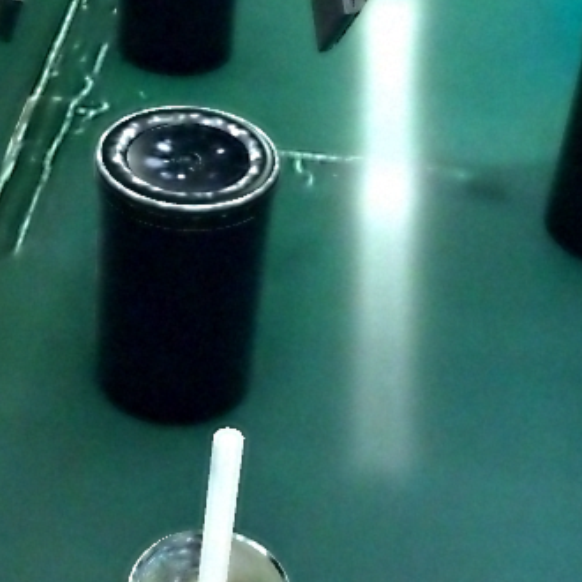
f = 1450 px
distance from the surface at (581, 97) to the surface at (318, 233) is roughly 12 centimeters
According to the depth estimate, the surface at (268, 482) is 51 centimeters from the camera.
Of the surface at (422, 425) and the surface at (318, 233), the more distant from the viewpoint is the surface at (318, 233).
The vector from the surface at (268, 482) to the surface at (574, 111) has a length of 21 centimeters.
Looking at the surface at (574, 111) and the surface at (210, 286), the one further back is the surface at (574, 111).
